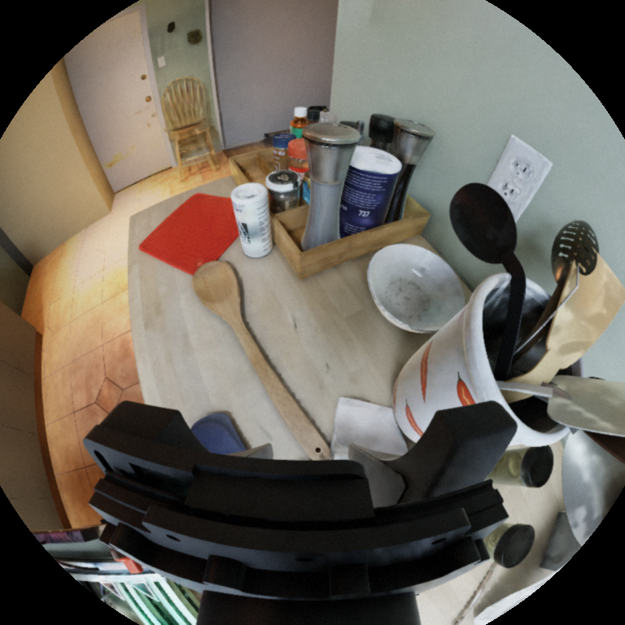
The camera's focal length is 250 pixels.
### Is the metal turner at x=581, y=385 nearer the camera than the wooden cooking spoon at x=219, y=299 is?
yes

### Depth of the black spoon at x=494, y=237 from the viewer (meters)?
approximately 0.183 m

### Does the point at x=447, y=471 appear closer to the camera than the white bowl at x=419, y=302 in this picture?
yes

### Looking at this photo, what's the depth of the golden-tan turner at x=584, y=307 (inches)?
approximately 4.7 in

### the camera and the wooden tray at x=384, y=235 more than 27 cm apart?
yes

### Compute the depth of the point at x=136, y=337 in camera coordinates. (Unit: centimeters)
approximately 29.7 cm

